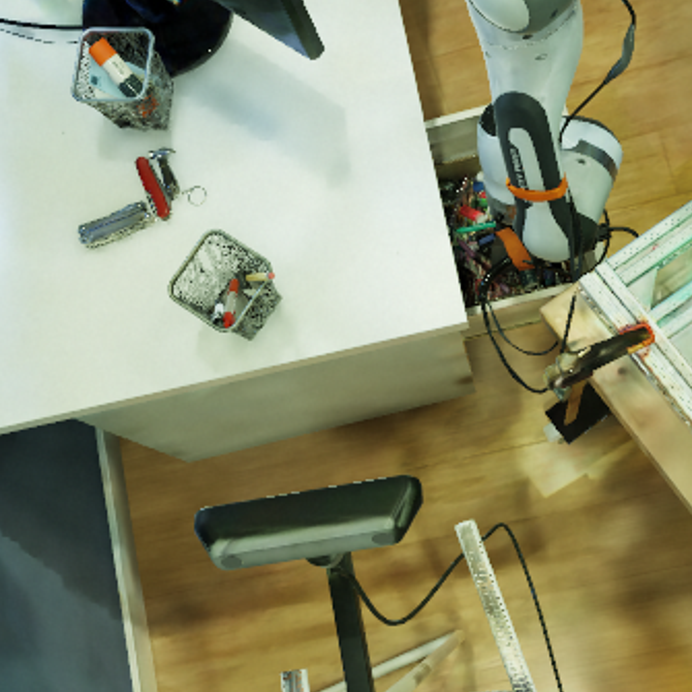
Could you estimate how far the multitool located at column 122, row 219 is from the camera?
Options: 0.7 metres | 1.3 metres
-> 1.3 metres
Report the point-to-point distance between the multitool located at column 122, row 219 and the mesh container located at column 269, row 306. (in m) Round it.
-> 0.2 metres
checking depth order, the mesh container located at column 269, row 306 or the spot at column 678, row 381 nearer the camera?
Options: the spot at column 678, row 381 | the mesh container located at column 269, row 306
-> the spot at column 678, row 381
